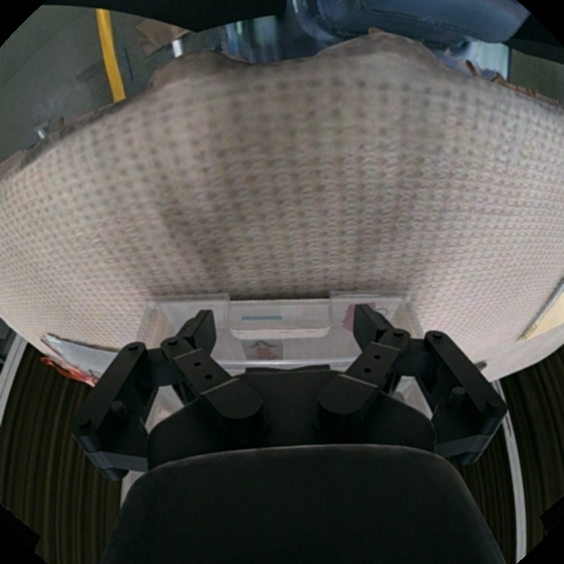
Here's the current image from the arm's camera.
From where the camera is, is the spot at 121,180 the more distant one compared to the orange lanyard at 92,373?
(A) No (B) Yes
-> A
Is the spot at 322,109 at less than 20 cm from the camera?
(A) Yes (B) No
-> A
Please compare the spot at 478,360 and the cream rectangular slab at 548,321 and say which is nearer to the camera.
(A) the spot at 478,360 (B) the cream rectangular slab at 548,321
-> B
